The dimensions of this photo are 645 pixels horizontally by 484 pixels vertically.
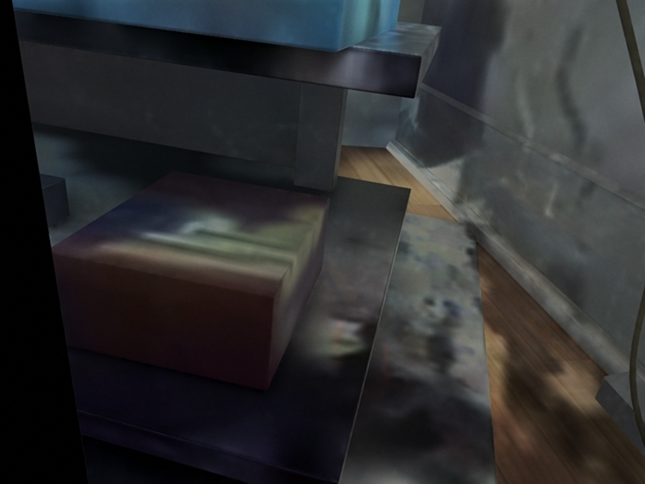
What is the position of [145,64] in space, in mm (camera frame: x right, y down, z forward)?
(-242, -242, 685)

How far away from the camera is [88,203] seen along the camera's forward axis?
52.4 cm

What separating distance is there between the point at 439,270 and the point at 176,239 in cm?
42.5

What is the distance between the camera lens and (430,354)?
0.503 meters

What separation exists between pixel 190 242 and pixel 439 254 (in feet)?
1.503

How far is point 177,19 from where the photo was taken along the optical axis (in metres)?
0.218

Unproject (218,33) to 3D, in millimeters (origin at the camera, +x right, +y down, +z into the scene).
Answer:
(-45, -90, 216)

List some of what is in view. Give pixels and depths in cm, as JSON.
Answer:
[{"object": "box", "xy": [179, 246], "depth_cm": 31.5}]

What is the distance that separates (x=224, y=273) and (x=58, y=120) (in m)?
0.608

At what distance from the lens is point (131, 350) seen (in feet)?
1.035

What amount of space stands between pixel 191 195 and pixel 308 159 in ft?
0.823

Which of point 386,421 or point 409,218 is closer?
point 386,421

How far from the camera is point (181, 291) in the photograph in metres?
0.287

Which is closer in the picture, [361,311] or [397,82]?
[397,82]

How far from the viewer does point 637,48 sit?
0.299 m

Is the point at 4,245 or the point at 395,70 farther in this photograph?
the point at 395,70

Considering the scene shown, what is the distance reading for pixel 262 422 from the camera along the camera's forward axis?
286 millimetres

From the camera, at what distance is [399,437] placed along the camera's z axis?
40.3cm
